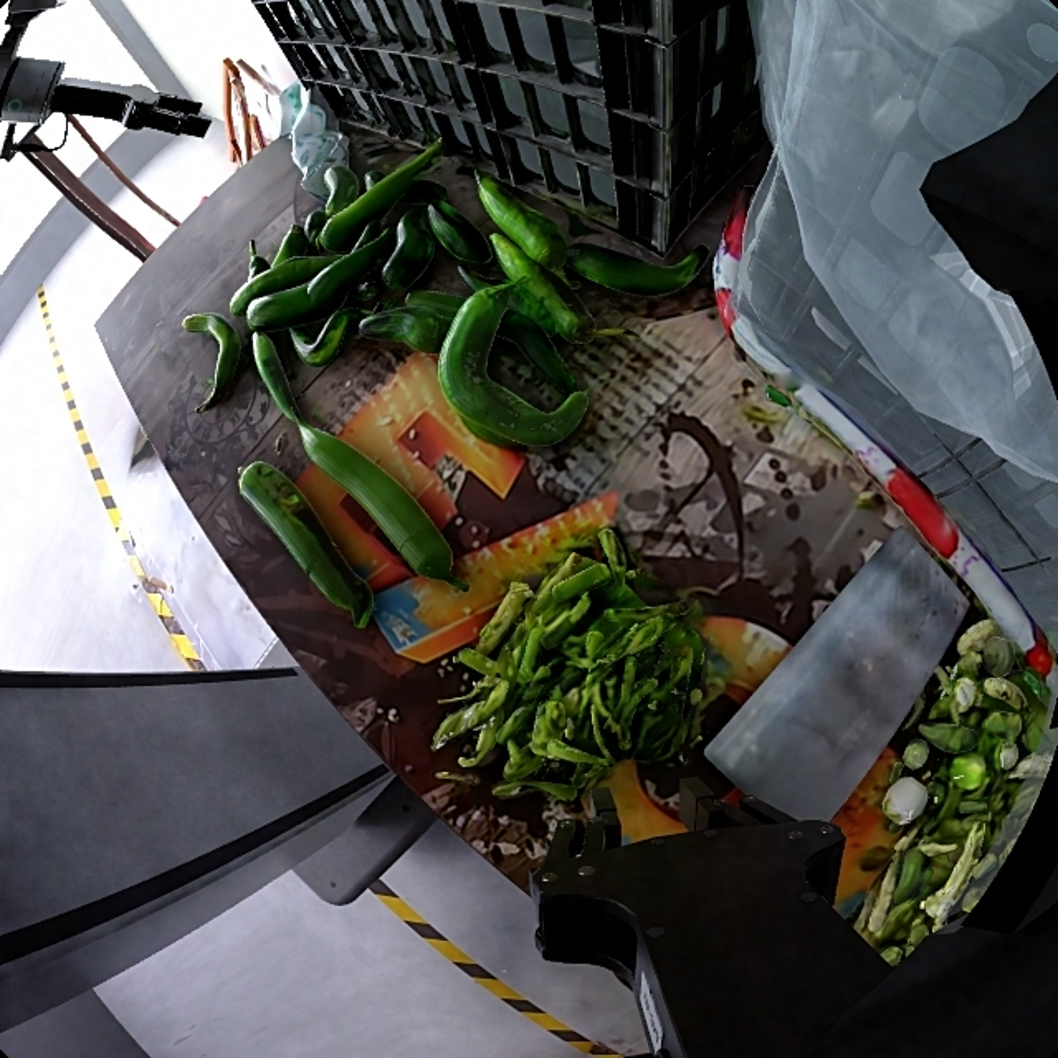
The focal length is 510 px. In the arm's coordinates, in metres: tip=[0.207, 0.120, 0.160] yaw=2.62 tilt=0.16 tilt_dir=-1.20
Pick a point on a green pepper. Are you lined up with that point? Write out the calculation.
Green pepper: at (609, 262)
Spot straight below the gripper: (632, 760)
Error right in the picture ≈ 0.011 m (as if seen from straight overhead; perspective puts the point's pixel left of the landing spot)
Error up in the picture ≈ 0.289 m
Picture right, in the arm's axes = (cos(yaw), sin(yaw)) = (cos(2.62), sin(2.62)) = (-0.867, 0.498)
Picture up, in the arm's axes = (-sin(yaw), cos(yaw)) = (-0.498, -0.867)
Move = error right · picture right + error up · picture up = 0.011 · (-0.867, 0.498) + 0.289 · (-0.498, -0.867) = (-0.153, -0.245) m
Target = tip + move = (0.207, 0.120) + (-0.153, -0.245) = (0.054, -0.125) m
Distance to move = √((-0.153)² + (-0.245)²) = 0.289 m
Lined up (within 0.02 m)? 0.289 ≥ 0.02, so no
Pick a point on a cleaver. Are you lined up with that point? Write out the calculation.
Cleaver: at (797, 711)
Spot straight below the gripper: (632, 760)
Error right in the picture ≈ 0.090 m
Error up in the picture ≈ 0.017 m
Picture right, in the arm's axes = (cos(yaw), sin(yaw)) = (cos(2.62), sin(2.62)) = (-0.867, 0.498)
Picture up, in the arm's axes = (-sin(yaw), cos(yaw)) = (-0.498, -0.867)
Move = error right · picture right + error up · picture up = 0.090 · (-0.867, 0.498) + 0.017 · (-0.498, -0.867) = (-0.086, 0.030) m
Target = tip + move = (0.207, 0.120) + (-0.086, 0.030) = (0.121, 0.150) m
Distance to move = √((-0.086)² + 0.030²) = 0.091 m
Lined up (within 0.02 m)? 0.091 ≥ 0.02, so no
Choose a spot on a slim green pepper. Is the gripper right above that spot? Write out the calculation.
Slim green pepper: at (334, 324)
Spot straight below the gripper: (632, 760)
Error right in the picture ≈ -0.173 m
Error up in the picture ≈ 0.275 m
Picture right, in the arm's axes = (cos(yaw), sin(yaw)) = (cos(2.62), sin(2.62)) = (-0.867, 0.498)
Picture up, in the arm's axes = (-sin(yaw), cos(yaw)) = (-0.498, -0.867)
Move = error right · picture right + error up · picture up = -0.173 · (-0.867, 0.498) + 0.275 · (-0.498, -0.867) = (0.013, -0.325) m
Target = tip + move = (0.207, 0.120) + (0.013, -0.325) = (0.220, -0.205) m
Distance to move = √(0.013² + (-0.325)²) = 0.325 m
Lined up (within 0.02 m)? 0.325 ≥ 0.02, so no
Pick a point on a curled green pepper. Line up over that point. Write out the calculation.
Curled green pepper: at (501, 410)
Spot straight below the gripper: (632, 760)
Error right in the picture ≈ -0.059 m
Error up in the picture ≈ 0.191 m
Picture right, in the arm's axes = (cos(yaw), sin(yaw)) = (cos(2.62), sin(2.62)) = (-0.867, 0.498)
Picture up, in the arm's axes = (-sin(yaw), cos(yaw)) = (-0.498, -0.867)
Move = error right · picture right + error up · picture up = -0.059 · (-0.867, 0.498) + 0.191 · (-0.498, -0.867) = (-0.044, -0.195) m
Target = tip + move = (0.207, 0.120) + (-0.044, -0.195) = (0.163, -0.075) m
Distance to move = √((-0.044)² + (-0.195)²) = 0.200 m
Lined up to begin with (within 0.02 m)? 0.200 ≥ 0.02, so no
